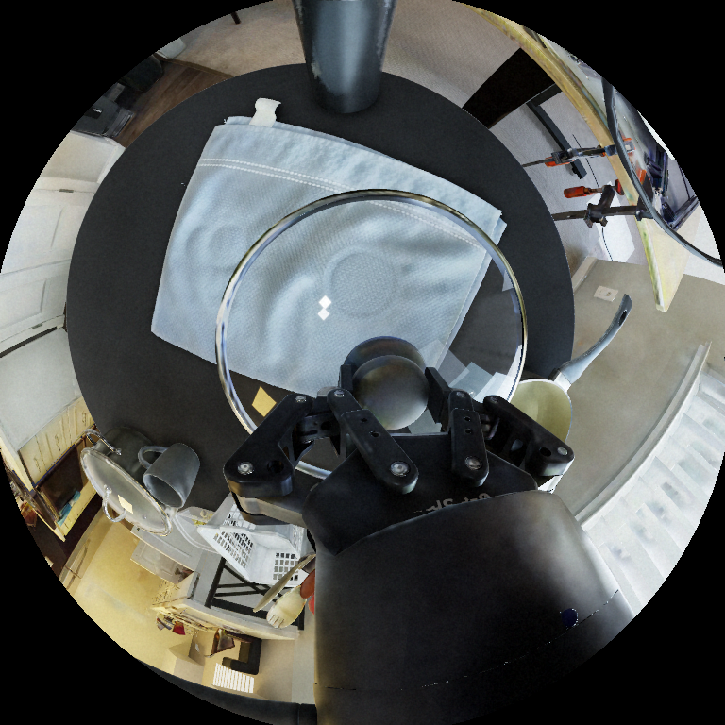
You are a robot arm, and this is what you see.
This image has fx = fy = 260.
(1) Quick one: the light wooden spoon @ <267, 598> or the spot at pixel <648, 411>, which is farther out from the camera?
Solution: spot at pixel <648, 411>
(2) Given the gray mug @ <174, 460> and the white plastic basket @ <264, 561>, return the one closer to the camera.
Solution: gray mug
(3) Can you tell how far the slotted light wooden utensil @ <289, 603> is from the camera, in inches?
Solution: 10.5
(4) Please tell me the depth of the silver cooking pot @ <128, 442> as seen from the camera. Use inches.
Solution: 13.4
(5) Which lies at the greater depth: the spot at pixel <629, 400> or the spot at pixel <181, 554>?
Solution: spot at pixel <181, 554>
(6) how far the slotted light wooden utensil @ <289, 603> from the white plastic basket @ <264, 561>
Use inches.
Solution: 11.7
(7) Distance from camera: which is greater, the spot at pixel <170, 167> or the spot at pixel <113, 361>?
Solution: spot at pixel <113, 361>
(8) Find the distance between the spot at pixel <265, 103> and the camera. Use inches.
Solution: 7.5
